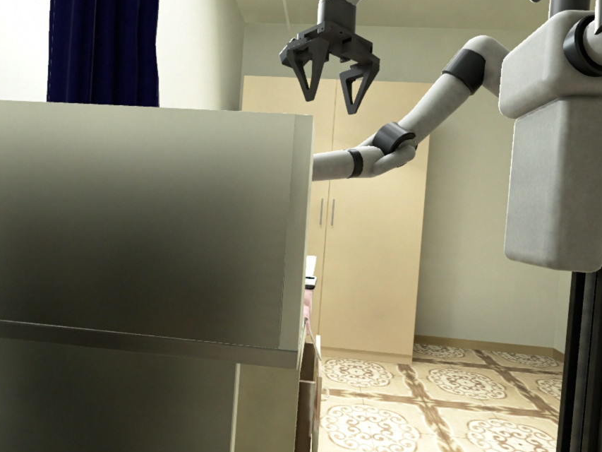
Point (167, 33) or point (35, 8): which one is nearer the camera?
Point (35, 8)
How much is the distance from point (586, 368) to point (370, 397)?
161.3 cm
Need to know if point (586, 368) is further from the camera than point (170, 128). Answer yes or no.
Yes
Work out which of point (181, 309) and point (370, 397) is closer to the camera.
Point (181, 309)
